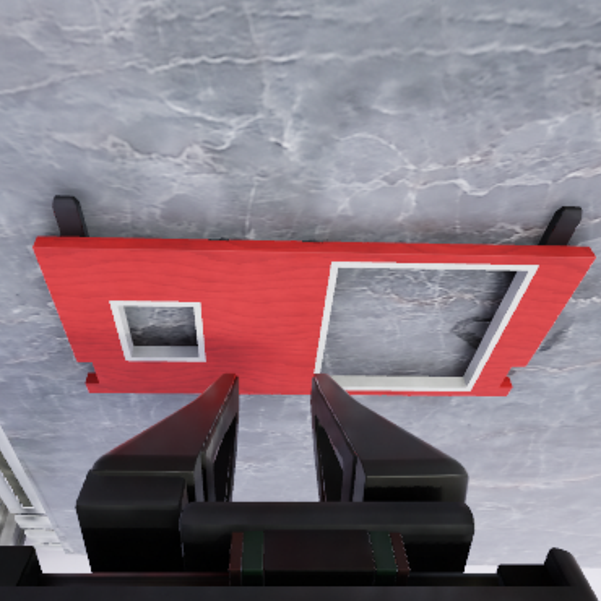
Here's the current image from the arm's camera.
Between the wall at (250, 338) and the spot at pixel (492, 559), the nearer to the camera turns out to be the wall at (250, 338).
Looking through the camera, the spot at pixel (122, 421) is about 0.274 metres away.
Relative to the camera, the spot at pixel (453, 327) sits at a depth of 0.229 metres.
